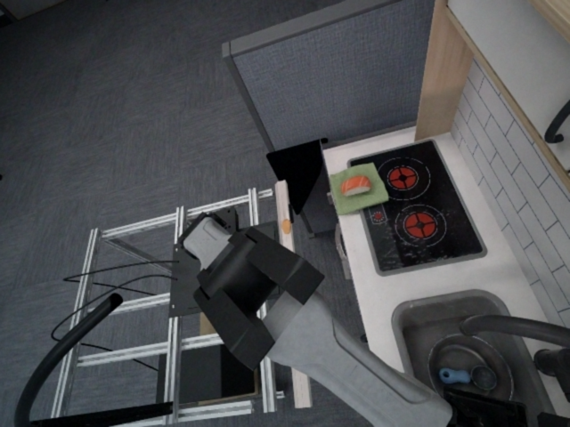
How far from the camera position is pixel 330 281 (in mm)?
1234

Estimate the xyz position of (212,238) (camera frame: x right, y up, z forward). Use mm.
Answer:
(-95, -33, 399)

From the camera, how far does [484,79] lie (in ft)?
1.619

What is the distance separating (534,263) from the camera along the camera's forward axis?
0.474 m

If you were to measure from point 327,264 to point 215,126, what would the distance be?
3.616ft

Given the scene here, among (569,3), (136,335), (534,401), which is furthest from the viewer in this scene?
(136,335)

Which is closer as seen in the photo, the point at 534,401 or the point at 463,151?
the point at 534,401

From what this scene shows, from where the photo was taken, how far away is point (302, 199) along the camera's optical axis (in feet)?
3.512

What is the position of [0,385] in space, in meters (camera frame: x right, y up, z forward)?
(-1.326, -0.803, 1.418)

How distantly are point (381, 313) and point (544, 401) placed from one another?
0.791 feet

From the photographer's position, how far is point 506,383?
18.80 inches

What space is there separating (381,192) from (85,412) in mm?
1480

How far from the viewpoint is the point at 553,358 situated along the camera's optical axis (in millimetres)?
411

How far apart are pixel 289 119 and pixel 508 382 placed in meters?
0.658

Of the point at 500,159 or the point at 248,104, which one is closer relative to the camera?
the point at 500,159

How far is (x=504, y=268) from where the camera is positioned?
1.716ft

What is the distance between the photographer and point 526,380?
1.503 feet

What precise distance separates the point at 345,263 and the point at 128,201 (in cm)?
150.4

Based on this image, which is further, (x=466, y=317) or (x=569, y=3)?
(x=466, y=317)

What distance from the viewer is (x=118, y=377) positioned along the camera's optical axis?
1286 millimetres

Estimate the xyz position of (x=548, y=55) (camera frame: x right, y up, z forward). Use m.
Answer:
(0.236, 0.141, 0.272)

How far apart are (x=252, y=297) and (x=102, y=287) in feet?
5.039

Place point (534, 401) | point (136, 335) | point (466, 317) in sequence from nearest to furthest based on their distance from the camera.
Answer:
point (534, 401)
point (466, 317)
point (136, 335)
